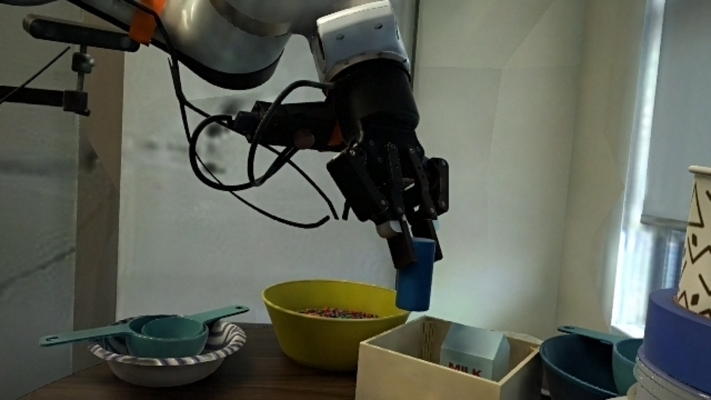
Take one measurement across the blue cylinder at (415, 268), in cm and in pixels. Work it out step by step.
Actual size ≈ 6.1 cm
Edges: (411, 310), (419, 237)
Apparent size = sqrt((419 - 411)^2 + (310 - 237)^2) = 73 px
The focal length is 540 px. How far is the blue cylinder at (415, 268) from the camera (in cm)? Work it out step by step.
Depth = focal length * actual size / apparent size = 540 * 6.1 / 73 = 45.1 cm
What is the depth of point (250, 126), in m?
0.505
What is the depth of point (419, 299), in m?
0.453
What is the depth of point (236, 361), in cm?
58.3
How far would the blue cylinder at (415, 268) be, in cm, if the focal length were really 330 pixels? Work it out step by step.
Depth = focal length * actual size / apparent size = 330 * 6.1 / 73 = 27.6 cm
